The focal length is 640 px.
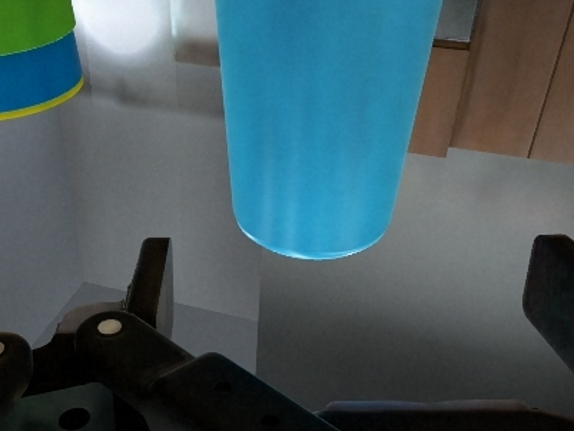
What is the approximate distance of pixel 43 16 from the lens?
11.03 inches

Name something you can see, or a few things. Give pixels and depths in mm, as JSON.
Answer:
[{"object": "light blue cup", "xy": [341, 66], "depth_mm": 169}]

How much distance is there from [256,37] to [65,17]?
16.4 cm

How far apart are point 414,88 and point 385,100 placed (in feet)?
0.041

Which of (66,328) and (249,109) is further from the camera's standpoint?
(249,109)

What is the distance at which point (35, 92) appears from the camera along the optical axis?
0.949ft

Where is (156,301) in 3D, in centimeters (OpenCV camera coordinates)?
(-2.5, 1.6, 12.0)

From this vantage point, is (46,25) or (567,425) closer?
(567,425)

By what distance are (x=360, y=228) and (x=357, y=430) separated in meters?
0.119

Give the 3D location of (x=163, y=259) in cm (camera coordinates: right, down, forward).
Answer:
(-2.6, 1.0, 13.6)

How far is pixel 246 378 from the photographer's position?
0.290 feet

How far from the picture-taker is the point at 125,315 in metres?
0.110

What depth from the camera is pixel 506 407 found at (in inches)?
3.84

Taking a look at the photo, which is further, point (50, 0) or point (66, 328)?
point (50, 0)

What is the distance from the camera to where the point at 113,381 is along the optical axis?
97 millimetres

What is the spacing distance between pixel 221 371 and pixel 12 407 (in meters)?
0.034

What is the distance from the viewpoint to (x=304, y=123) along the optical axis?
180 mm

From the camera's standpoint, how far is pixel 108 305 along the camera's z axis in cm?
12.3
